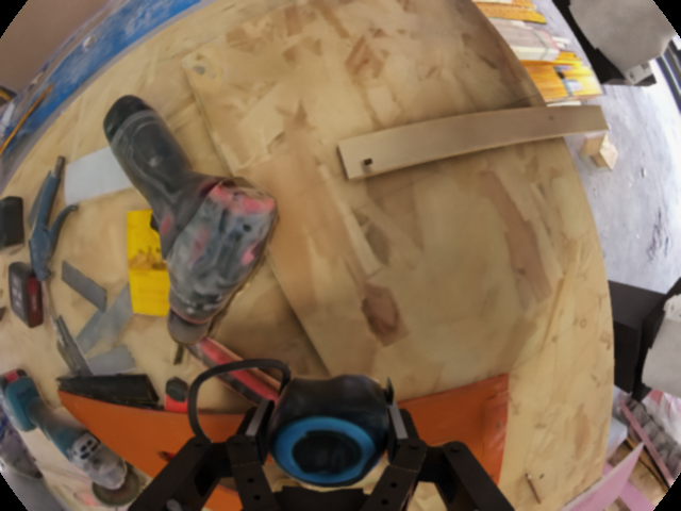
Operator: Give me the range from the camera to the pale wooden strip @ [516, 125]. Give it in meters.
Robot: 0.194 m
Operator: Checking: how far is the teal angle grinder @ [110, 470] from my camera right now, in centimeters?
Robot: 20.8 cm
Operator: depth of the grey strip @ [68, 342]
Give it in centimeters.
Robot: 24.1 cm
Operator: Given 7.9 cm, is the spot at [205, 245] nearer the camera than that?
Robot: no
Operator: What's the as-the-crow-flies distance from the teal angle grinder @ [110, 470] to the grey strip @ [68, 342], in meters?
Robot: 0.192 m
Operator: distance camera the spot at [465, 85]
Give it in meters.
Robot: 0.203 m
